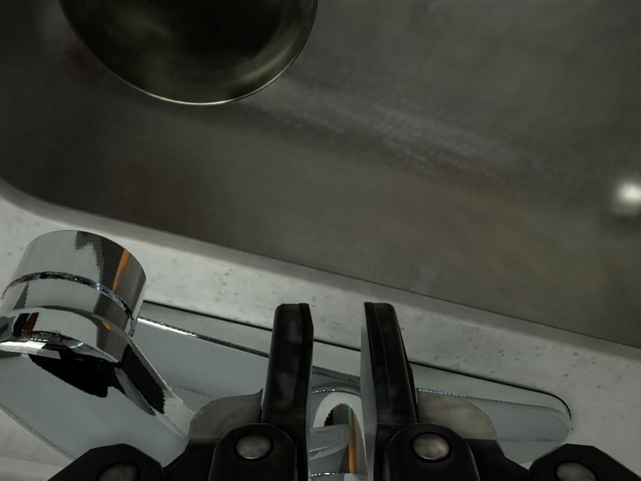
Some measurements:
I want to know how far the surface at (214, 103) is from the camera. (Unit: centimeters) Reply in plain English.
Relative to the camera, the surface at (214, 103) sits at a depth of 24.7 centimeters.

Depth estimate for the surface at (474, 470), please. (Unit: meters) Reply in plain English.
The estimated depth of the surface at (474, 470) from the camera is 0.090 meters.

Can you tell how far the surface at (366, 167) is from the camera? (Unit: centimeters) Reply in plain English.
Relative to the camera, the surface at (366, 167) sits at a depth of 39.5 centimeters.

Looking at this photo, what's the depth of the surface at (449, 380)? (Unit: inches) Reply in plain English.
In camera coordinates, the surface at (449, 380) has a depth of 12.8 inches.

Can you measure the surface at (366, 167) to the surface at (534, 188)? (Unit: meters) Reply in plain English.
Between the surface at (366, 167) and the surface at (534, 188), the distance is 0.115 meters.

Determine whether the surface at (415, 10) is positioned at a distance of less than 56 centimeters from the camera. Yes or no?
yes

